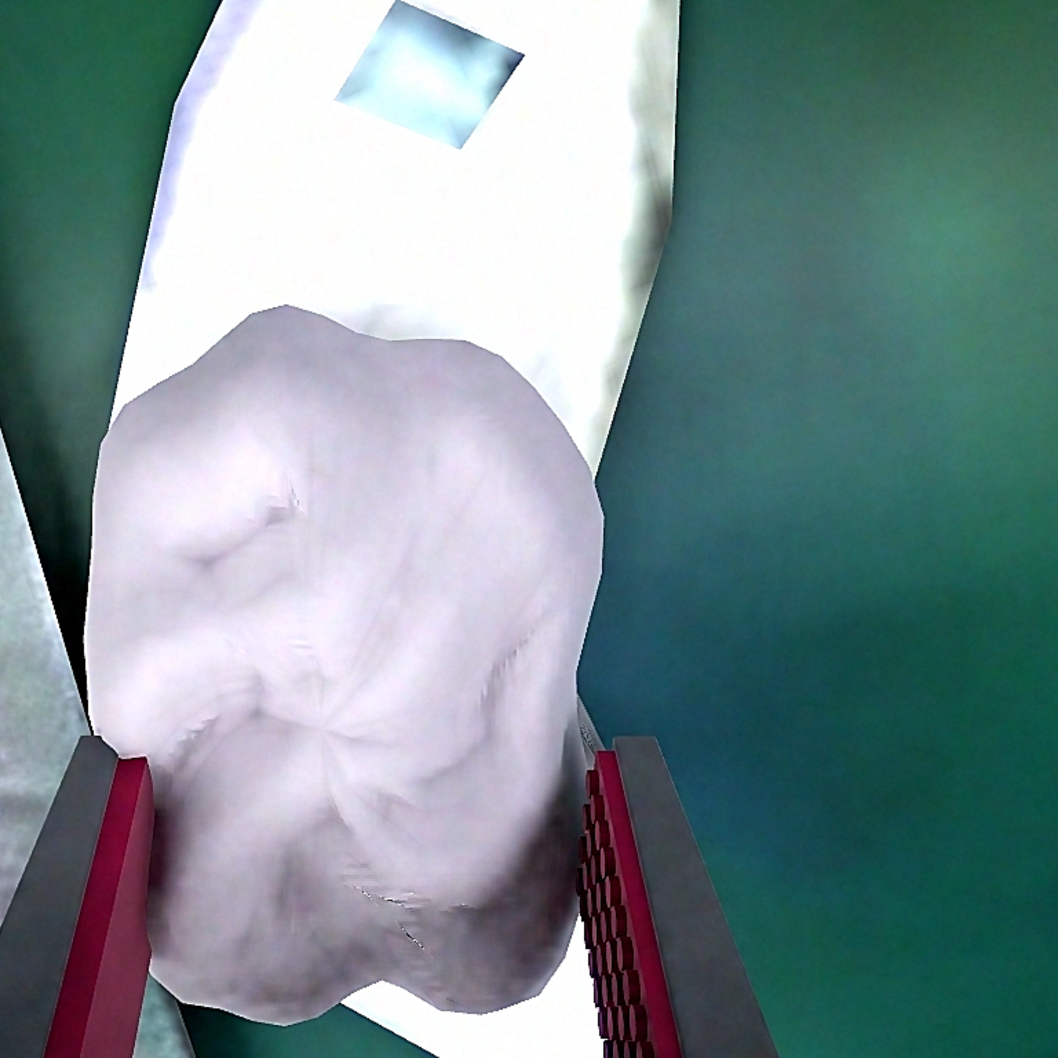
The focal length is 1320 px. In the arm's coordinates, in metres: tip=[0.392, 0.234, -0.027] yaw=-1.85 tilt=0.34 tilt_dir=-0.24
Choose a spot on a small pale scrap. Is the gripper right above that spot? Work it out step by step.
Small pale scrap: pixel (449, 77)
Spot straight below the gripper: (376, 691)
Gap right in the picture ≈ 0.010 m
Gap up in the picture ≈ 0.085 m
Picture right, in the arm's axes = (cos(yaw), sin(yaw)) = (cos(-1.85), sin(-1.85)) = (-0.276, -0.961)
Picture up, in the arm's axes = (-sin(yaw), cos(yaw)) = (0.961, -0.276)
Move = gap right · picture right + gap up · picture up = 0.010 · (-0.276, -0.961) + 0.085 · (0.961, -0.276) = (0.079, -0.033) m
New position = tip + move = (0.392, 0.234) + (0.079, -0.033) = (0.471, 0.201) m
Length of the move = √(0.079² + (-0.033)²) = 0.086 m
Lined up (within 0.02 m)? 0.086 ≥ 0.02, so no
